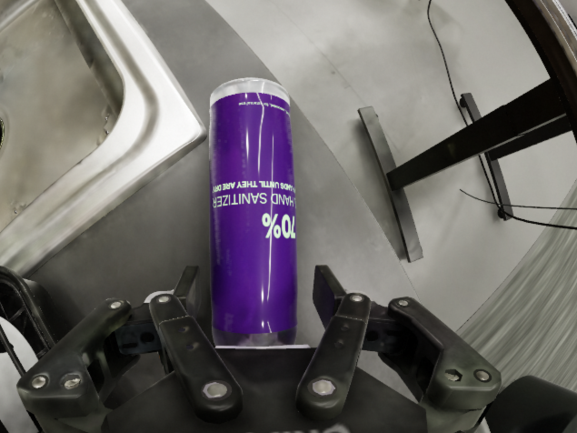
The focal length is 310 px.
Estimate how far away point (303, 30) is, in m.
1.097
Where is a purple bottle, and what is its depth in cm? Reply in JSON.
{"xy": [264, 278], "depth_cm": 14.5}
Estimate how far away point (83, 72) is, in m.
0.328
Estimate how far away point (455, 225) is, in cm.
106.8
